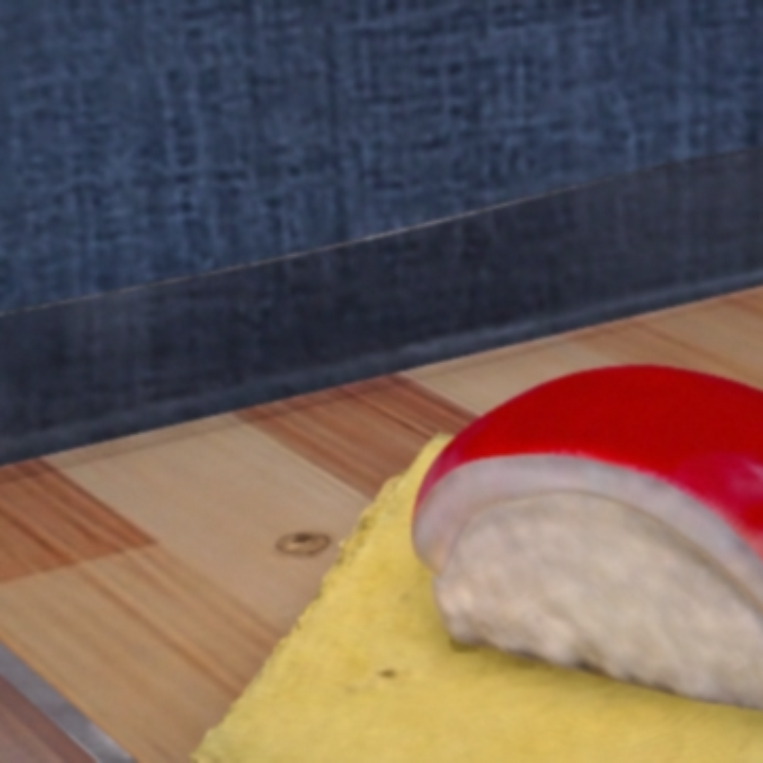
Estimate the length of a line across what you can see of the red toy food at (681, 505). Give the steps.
Real size ≈ 3.7 cm
Opposite edges: (638, 686), (713, 375)
Apparent size = √((713 - 638)² + (686 - 375)²) = 320 px
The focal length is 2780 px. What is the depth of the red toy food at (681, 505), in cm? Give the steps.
Distance from the camera = focal length · real size / apparent size = 2780 · 3.7 / 320 = 32.1 cm
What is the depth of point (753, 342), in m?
0.455
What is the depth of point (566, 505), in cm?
31.5
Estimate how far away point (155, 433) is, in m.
0.425
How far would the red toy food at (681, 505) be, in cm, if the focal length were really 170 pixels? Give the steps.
Distance from the camera = focal length · real size / apparent size = 170 · 3.7 / 320 = 2.0 cm
